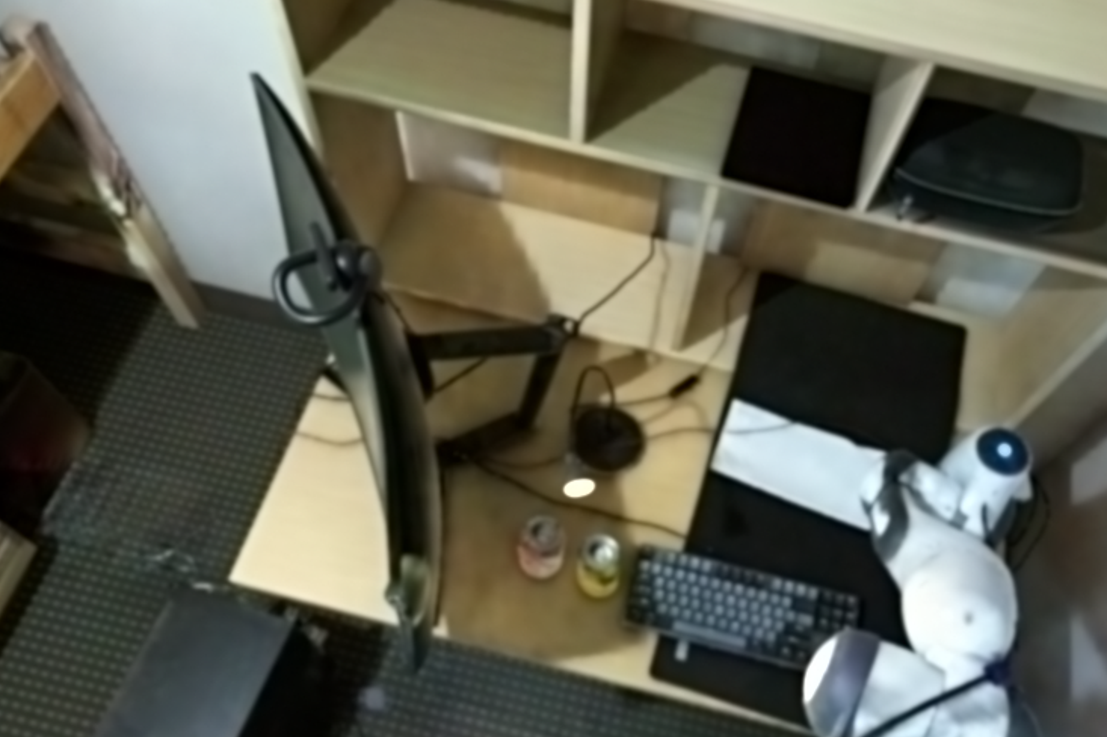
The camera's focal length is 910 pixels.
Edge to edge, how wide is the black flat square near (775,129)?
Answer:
0.18 m.
